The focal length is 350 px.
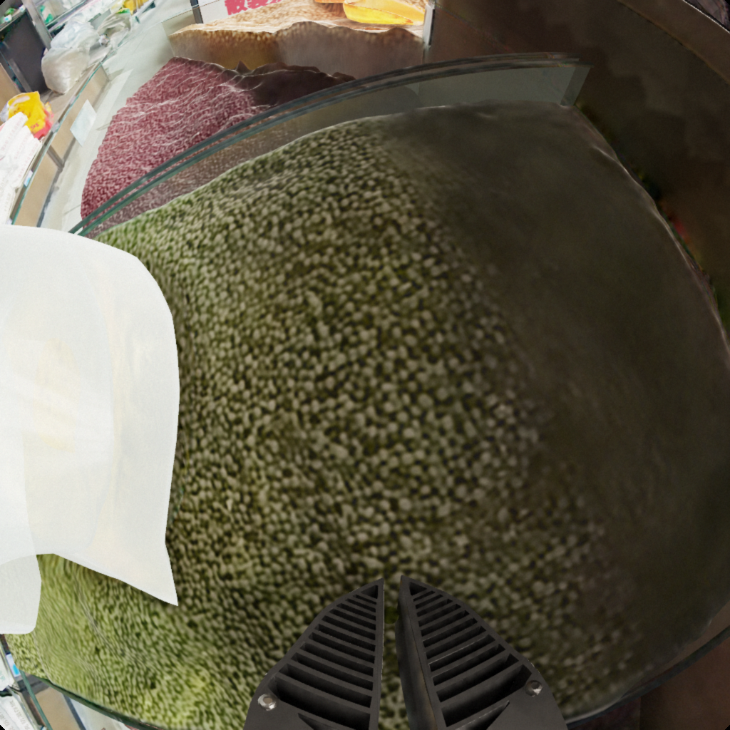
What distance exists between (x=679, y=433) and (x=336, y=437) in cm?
13.8

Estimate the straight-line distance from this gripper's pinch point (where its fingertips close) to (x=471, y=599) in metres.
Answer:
0.035

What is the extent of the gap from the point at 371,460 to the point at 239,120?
0.519 metres

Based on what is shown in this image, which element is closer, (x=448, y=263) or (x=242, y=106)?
(x=448, y=263)

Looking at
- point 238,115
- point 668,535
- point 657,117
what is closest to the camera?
point 668,535

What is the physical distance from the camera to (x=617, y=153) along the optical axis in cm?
15.6

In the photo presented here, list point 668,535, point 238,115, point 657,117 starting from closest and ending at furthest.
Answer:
point 668,535, point 657,117, point 238,115

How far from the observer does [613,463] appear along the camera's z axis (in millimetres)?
101

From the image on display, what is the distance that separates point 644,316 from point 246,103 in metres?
0.584

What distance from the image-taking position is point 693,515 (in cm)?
8.8

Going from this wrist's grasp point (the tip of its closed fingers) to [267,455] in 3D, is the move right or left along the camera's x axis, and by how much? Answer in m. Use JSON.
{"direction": "left", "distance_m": 0.045}

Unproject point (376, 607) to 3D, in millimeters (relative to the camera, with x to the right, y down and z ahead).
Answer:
(3, 58, 71)

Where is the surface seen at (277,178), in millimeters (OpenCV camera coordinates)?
(-44, -94, 158)

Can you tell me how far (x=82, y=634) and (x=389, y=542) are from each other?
0.198 m

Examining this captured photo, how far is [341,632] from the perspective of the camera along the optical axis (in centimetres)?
6.2

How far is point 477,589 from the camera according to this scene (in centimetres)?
9.9

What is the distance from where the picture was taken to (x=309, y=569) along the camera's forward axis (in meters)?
0.119

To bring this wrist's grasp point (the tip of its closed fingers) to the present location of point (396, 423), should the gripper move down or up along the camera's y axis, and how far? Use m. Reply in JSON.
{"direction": "up", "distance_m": 0.050}

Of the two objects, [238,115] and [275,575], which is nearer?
[275,575]

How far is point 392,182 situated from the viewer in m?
0.141

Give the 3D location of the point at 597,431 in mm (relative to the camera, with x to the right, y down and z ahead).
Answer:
(83, 24, 106)

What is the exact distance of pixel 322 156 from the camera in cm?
15.4

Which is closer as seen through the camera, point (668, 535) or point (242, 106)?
point (668, 535)

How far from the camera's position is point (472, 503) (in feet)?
0.362

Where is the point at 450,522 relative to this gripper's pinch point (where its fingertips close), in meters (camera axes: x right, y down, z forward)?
(0.022, -0.016, 0.028)

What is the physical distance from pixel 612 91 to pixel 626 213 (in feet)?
0.309

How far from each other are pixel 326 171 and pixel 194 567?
19.2cm
